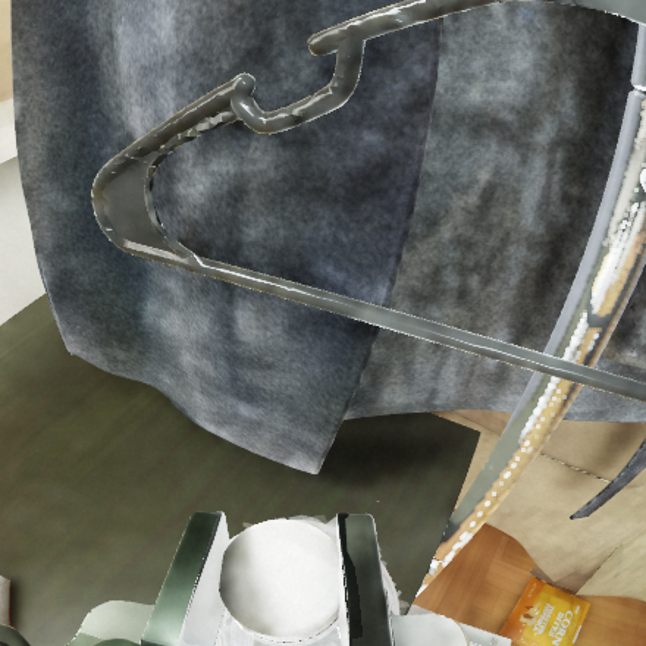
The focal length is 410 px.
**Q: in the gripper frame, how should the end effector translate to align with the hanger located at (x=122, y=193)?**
Left by 7.6 cm, then up by 8.6 cm

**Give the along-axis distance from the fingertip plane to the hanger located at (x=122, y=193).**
~9.2 cm

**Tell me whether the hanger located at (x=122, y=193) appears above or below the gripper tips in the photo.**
Above

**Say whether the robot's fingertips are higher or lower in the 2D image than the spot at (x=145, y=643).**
Higher

